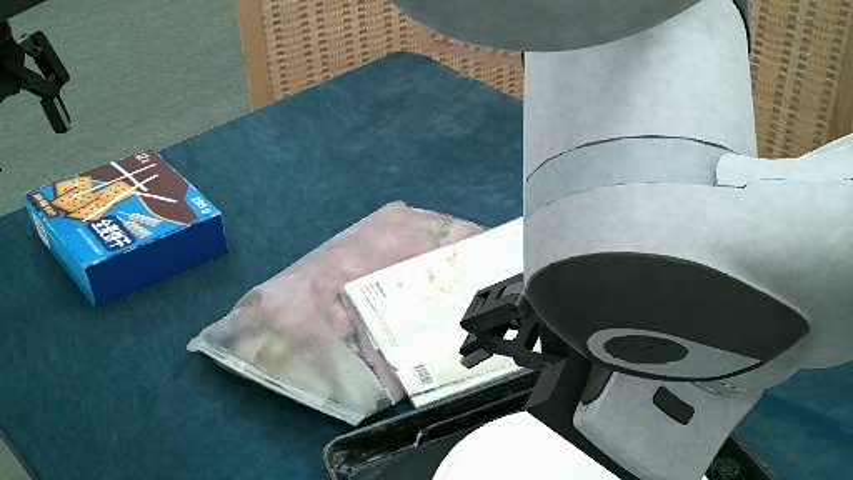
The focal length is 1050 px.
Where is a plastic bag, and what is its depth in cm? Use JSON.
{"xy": [262, 337], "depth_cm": 91.3}
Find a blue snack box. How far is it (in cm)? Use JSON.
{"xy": [174, 224], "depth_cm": 101.8}
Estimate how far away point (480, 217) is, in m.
1.088
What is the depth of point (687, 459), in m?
0.486
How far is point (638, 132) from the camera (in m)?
0.392
